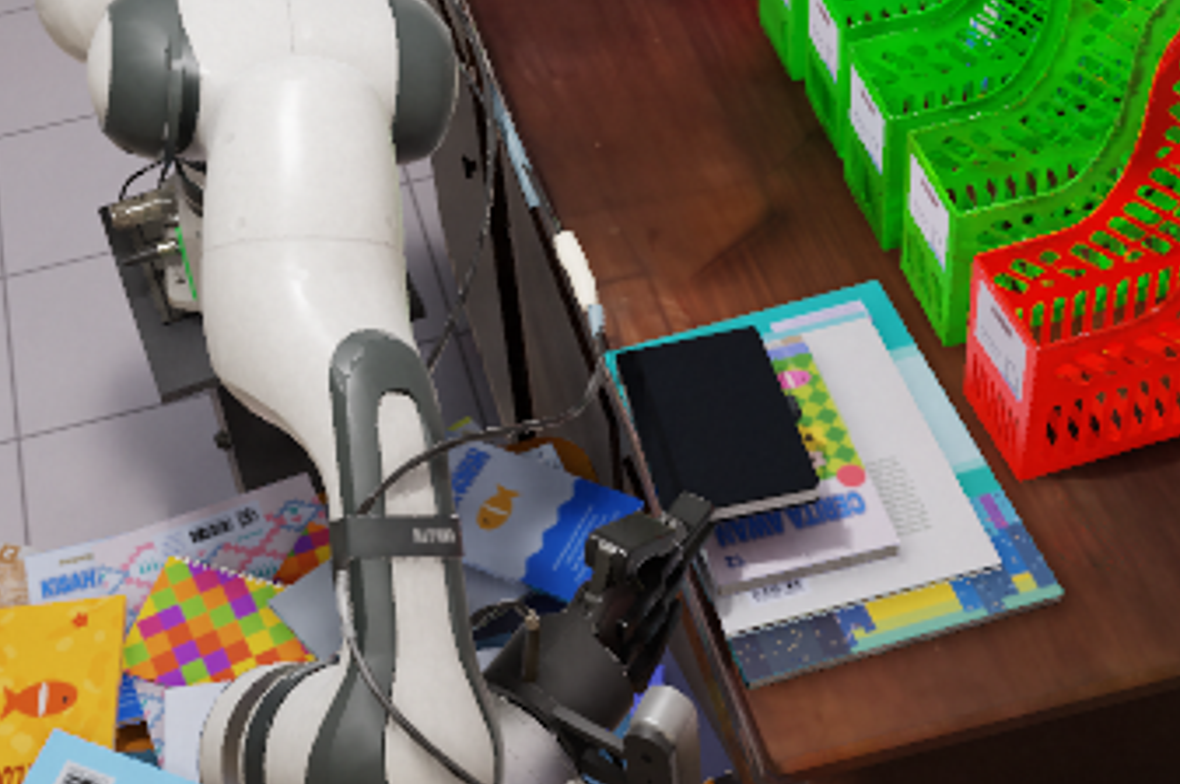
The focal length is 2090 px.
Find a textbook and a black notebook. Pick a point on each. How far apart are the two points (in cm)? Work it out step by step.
Textbook: at (1038, 586), depth ≈ 124.5 cm
Black notebook: at (719, 456), depth ≈ 126.0 cm
Difference in the image plane ≈ 20.1 cm
Depth difference = 126.0 - 124.5 = 1.5 cm
Straight-line distance = √(difference in the image plane² + depth difference²) = √(20.1² + 1.5²) = 20.2 cm
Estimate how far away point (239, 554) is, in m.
1.586
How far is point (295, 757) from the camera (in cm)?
99.0
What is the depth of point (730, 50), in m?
1.650
